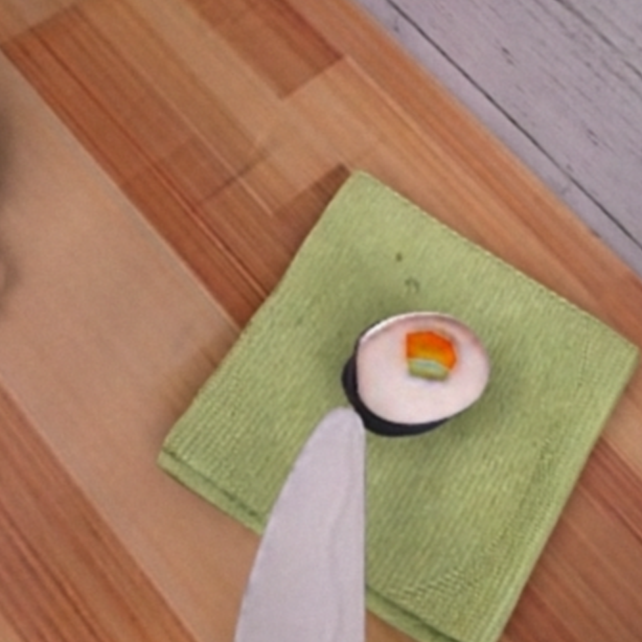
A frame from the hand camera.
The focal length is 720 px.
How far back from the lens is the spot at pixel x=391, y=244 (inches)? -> 8.7
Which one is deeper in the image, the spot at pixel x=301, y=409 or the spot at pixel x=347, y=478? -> spot at pixel x=301, y=409
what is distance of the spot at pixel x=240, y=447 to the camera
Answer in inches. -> 8.0
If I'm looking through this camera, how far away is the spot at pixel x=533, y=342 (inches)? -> 8.5
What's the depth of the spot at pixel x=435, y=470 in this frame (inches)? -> 8.1
